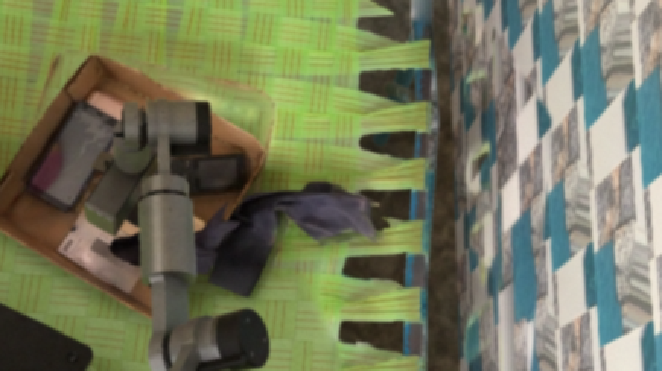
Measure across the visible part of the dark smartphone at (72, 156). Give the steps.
True size ≈ 15.8 cm
Opposite edges: (45, 201), (102, 111)
Size in the image = √((102 − 45)² + (201 − 111)²) = 107 px
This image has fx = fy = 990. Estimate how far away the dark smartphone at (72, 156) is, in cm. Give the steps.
Distance from the camera = focal length × true size ÷ size in the image = 990 × 15.8 ÷ 107 = 146.2 cm
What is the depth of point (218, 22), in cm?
154.1
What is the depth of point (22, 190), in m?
1.452
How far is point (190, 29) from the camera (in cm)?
153.4
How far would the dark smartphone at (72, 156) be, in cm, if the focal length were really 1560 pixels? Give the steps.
Distance from the camera = focal length × true size ÷ size in the image = 1560 × 15.8 ÷ 107 = 230.4 cm
